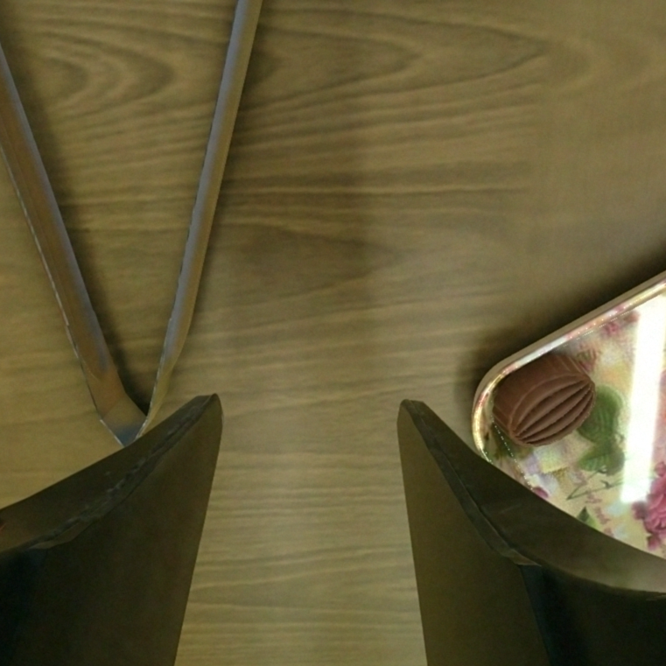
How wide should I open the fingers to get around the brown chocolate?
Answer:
4 centimeters.
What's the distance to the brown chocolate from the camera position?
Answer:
19 centimeters.
